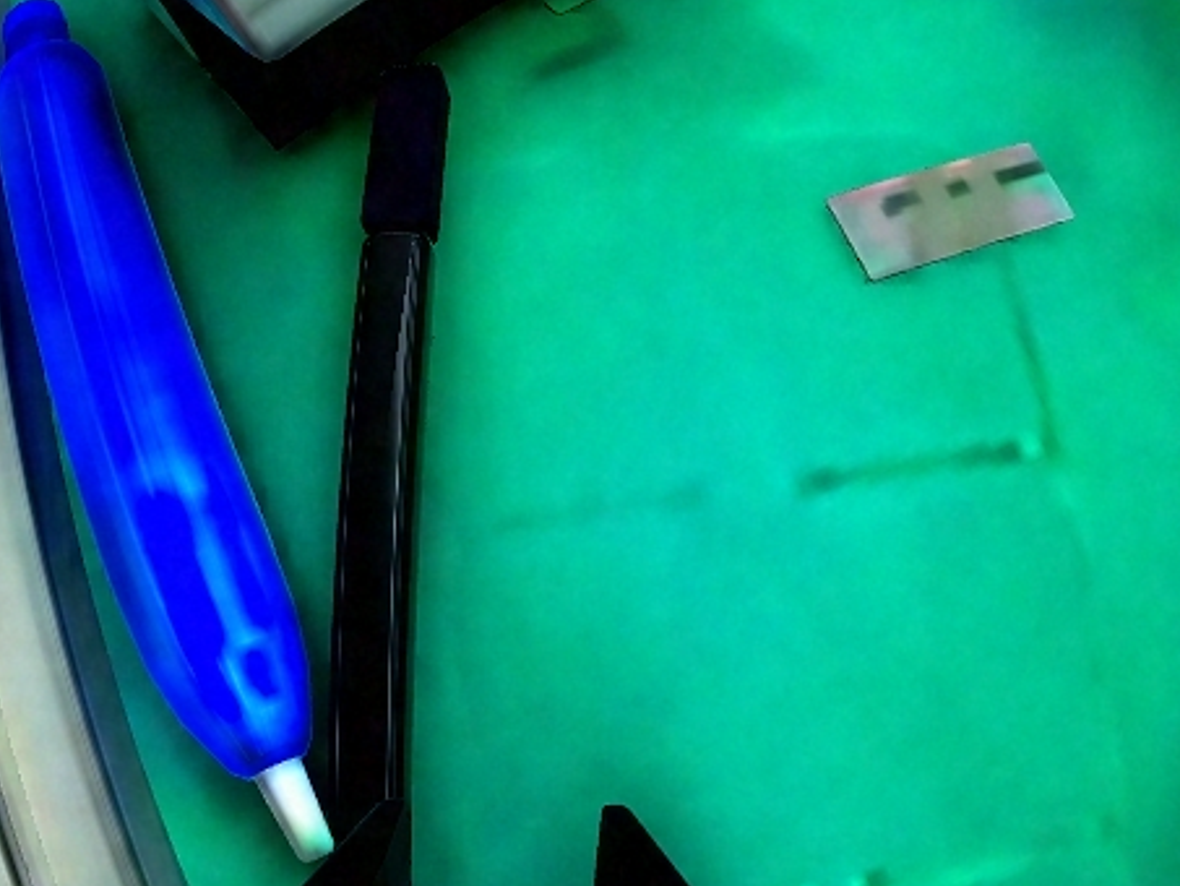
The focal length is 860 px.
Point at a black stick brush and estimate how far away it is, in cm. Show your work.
Position in the image: (376, 723)
Endpoints: (341, 453), (424, 458)
Size in pixels = sqrt((424 - 341)^2 + (458 - 453)^2) = 83 px
Physical size ≈ 1.3 cm
Depth = focal length * physical size / size in pixels = 860 * 1.3 / 83 = 13.5 cm
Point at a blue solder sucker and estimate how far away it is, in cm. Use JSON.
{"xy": [240, 707], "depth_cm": 11.5}
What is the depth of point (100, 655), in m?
0.13
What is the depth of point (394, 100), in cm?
14.1
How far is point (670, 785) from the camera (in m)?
0.13
